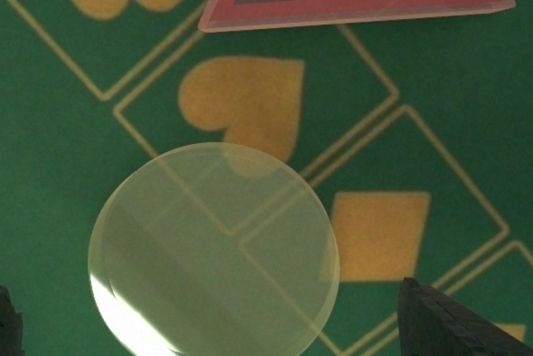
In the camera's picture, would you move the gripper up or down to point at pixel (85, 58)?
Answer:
Up.
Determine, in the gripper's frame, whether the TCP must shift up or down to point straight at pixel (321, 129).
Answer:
Up.
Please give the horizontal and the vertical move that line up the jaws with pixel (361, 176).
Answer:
Right by 3.5 cm, up by 1.5 cm.
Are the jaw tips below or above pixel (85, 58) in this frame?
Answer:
Below.
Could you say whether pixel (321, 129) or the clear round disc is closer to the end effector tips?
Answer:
The clear round disc.
